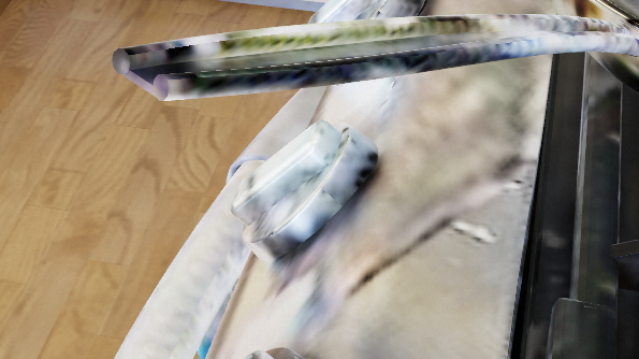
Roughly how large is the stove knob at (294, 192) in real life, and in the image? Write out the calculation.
Physical size ≈ 5.6 cm
Endpoints: (242, 235), (365, 136)
Size in pixels = √((365 - 242)² + (235 - 136)²) = 158 px
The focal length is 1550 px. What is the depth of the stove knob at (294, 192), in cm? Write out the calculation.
Distance = focal length · physical size / size in pixels = 1550 · 5.6 / 158 = 54.9 cm
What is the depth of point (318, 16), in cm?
65.4
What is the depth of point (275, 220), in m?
0.532
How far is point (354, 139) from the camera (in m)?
0.535
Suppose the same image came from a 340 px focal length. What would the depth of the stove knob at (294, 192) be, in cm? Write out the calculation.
Distance = focal length · physical size / size in pixels = 340 · 5.6 / 158 = 12.1 cm
